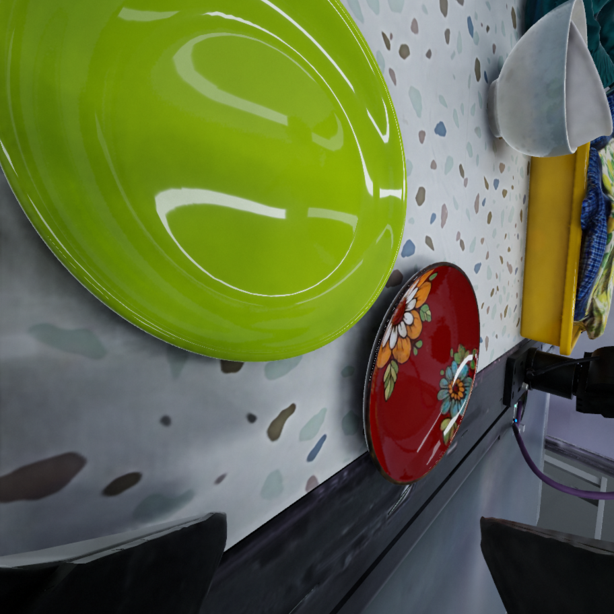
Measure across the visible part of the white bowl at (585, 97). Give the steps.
Real size ≈ 8.7 cm
Opposite edges: (575, 25), (591, 140)
Size in the image = √((591 - 575)² + (140 - 25)²) = 116 px
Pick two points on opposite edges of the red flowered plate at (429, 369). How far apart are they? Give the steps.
Real size ≈ 15.4 cm
Opposite edges: (393, 483), (449, 262)
Size in the image = √((449 - 393)² + (483 - 262)²) = 228 px
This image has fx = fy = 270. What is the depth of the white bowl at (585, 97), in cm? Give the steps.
Distance = focal length × real size / size in the image = 270 × 8.7 / 116 = 20.2 cm
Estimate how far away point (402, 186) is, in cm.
15.3
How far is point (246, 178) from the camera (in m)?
0.105
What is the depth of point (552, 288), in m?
0.388
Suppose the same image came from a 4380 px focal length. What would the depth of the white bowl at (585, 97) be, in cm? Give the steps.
Distance = focal length × real size / size in the image = 4380 × 8.7 / 116 = 328.5 cm
